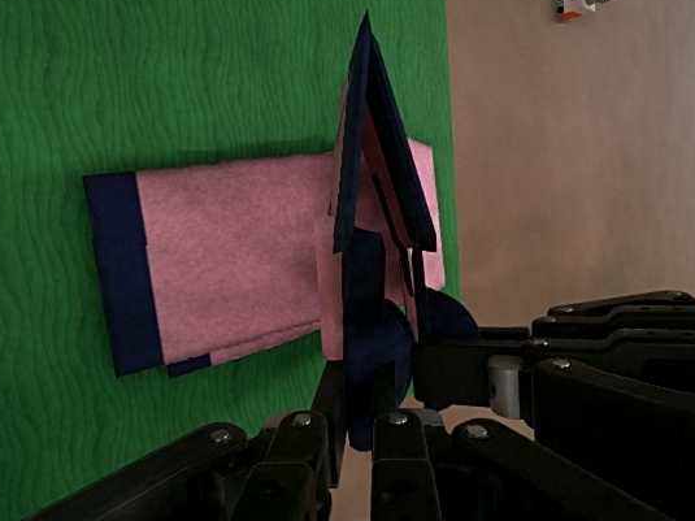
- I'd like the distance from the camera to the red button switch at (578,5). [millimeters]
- Around 636 millimeters.
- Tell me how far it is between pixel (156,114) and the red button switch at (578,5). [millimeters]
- Just about 607 millimeters.
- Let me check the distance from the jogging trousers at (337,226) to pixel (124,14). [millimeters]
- Straight line: 188 millimeters.
